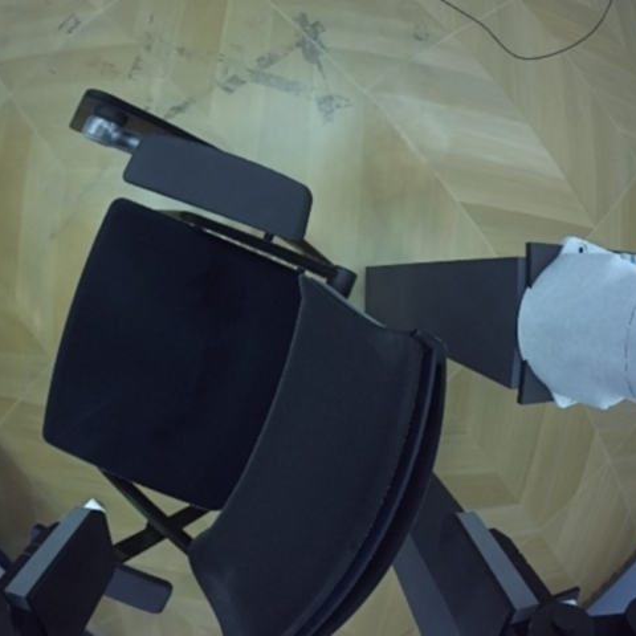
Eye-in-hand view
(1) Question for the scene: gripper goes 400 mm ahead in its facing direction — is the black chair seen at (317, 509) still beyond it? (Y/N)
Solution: N
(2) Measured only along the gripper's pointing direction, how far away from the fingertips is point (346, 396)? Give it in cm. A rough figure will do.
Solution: 29 cm
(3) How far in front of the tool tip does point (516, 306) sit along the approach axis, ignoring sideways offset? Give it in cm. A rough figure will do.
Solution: 29 cm
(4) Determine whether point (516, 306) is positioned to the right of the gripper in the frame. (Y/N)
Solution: Y
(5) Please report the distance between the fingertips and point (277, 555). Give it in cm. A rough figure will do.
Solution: 37 cm
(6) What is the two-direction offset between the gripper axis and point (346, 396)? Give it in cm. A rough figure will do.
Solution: right: 6 cm, down: 6 cm
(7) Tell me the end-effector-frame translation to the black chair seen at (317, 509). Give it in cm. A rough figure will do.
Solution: right: 3 cm, down: 17 cm, forward: 27 cm
